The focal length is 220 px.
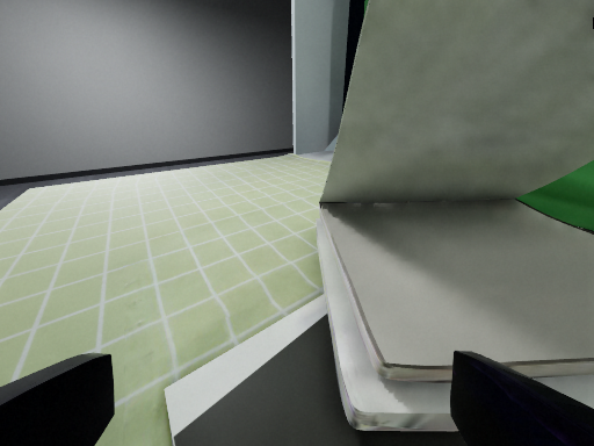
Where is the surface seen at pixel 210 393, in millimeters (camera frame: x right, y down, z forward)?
(-46, 90, 116)

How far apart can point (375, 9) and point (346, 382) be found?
0.562 feet

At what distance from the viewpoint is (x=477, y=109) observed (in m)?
0.144

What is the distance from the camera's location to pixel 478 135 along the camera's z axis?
163 mm

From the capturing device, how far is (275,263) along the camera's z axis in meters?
0.227

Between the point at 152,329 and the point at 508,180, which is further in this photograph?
the point at 508,180

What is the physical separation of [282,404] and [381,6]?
0.640 feet

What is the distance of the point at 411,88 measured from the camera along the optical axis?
131 millimetres

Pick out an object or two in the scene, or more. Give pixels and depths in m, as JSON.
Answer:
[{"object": "white book", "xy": [359, 394], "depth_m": 0.096}]

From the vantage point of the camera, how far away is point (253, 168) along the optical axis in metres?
0.583

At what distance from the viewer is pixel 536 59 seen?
11.8 cm

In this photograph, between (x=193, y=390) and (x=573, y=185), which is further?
(x=573, y=185)

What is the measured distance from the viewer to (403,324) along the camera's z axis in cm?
11.2

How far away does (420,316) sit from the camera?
0.117 m

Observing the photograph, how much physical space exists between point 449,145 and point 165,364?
0.834ft

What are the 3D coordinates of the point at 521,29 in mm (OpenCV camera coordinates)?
(108, -93, 105)

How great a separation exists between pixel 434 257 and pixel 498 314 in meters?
0.055

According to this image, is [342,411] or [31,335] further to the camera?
[31,335]
